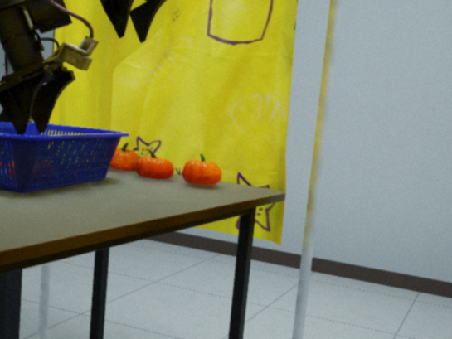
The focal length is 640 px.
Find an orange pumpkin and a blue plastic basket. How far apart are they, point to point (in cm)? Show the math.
Orange pumpkin: at (158, 167), depth ≈ 137.1 cm
Blue plastic basket: at (25, 153), depth ≈ 102.3 cm
Difference in the image plane ≈ 16.1 cm
Depth difference = 137.1 - 102.3 = 34.8 cm
Total distance = √(difference in the image plane² + depth difference²) = √(16.1² + 34.8²) = 38.3 cm
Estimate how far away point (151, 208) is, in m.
1.030
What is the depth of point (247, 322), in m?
2.730
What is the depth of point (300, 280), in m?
1.452
